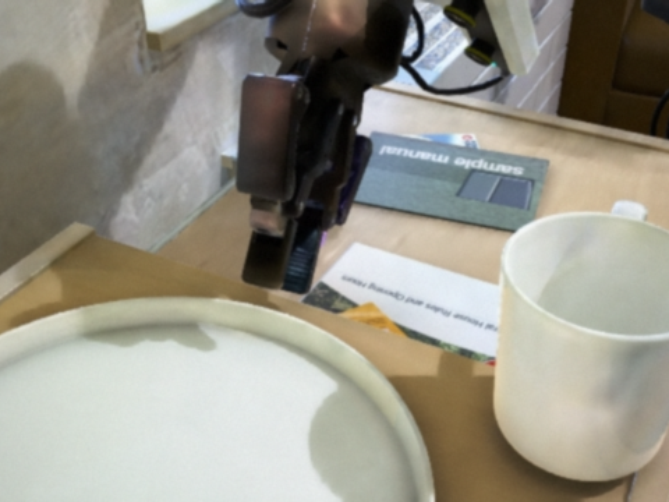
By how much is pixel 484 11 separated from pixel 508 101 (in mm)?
1025

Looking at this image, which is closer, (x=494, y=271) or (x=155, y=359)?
(x=155, y=359)

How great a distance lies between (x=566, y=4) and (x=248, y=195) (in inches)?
45.48

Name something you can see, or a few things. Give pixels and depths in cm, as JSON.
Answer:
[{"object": "grey booklet", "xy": [484, 184], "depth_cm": 67.2}, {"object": "white mug", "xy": [577, 331], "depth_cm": 33.0}]

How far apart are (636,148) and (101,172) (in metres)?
0.461

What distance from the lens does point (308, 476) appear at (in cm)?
39.2

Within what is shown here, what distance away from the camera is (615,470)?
0.377 meters

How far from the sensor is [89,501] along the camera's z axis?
0.380 m

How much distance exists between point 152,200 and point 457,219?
1.063ft

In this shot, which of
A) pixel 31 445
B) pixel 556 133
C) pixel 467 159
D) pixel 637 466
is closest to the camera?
pixel 637 466

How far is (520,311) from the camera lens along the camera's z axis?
1.148ft

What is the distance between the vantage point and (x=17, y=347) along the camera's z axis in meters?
0.457

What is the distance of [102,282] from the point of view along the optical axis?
52.0 centimetres

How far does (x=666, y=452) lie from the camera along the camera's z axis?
40.2cm

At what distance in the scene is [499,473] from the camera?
398 millimetres

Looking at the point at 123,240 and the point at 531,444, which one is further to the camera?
the point at 123,240

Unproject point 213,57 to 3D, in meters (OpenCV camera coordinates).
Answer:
(-0.119, -0.191, 0.848)

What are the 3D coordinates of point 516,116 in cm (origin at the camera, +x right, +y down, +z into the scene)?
(16.5, -12.2, 76.9)
